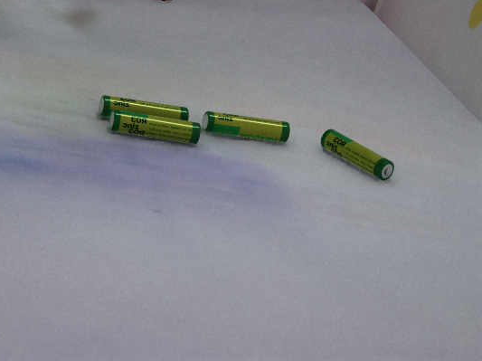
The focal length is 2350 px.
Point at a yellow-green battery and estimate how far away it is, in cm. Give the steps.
Pixel: (178, 131)
Endpoints: (109, 119), (200, 134)
Span in the image = √((200 − 109)² + (134 − 119)²) = 92 px
True span ≈ 4.4 cm
Distance = focal length × true span / span in the image = 2350 × 4.4 / 92 = 112.4 cm
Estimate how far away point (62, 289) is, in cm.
90.8
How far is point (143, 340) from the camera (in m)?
0.878
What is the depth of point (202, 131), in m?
1.138
